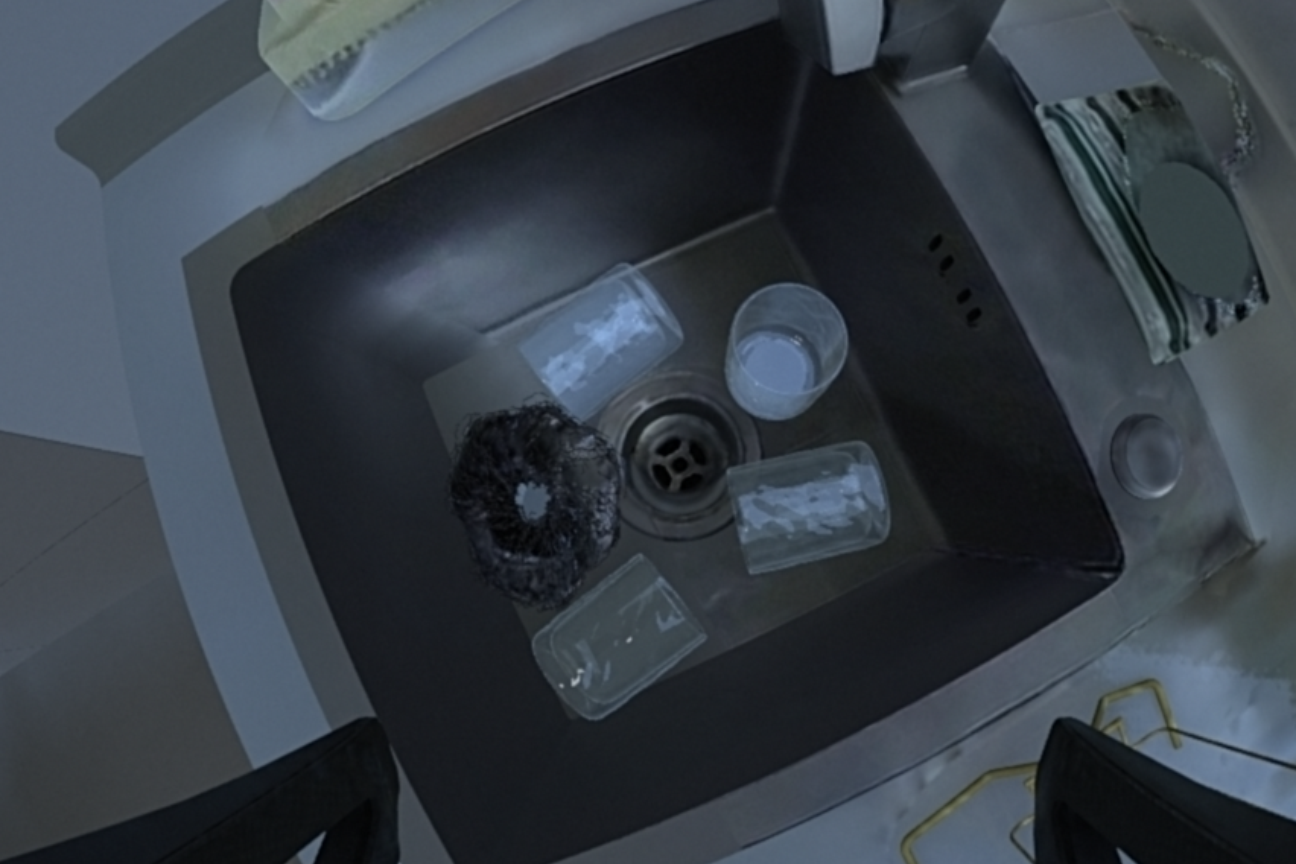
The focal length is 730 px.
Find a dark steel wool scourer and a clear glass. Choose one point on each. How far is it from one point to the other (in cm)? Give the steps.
Dark steel wool scourer: pixel (574, 508), depth ≈ 36.8 cm
Clear glass: pixel (630, 656), depth ≈ 41.6 cm
Offset across the image ≈ 9.2 cm
Depth offset = 41.6 − 36.8 = 4.8 cm
Straight-line distance = √(offset across the image² + depth offset²) = √(9.2² + 4.8²) = 10.4 cm
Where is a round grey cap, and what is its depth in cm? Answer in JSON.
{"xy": [1144, 469], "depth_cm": 27.5}
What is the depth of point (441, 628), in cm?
36.5
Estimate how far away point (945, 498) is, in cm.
43.6
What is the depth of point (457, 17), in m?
0.29
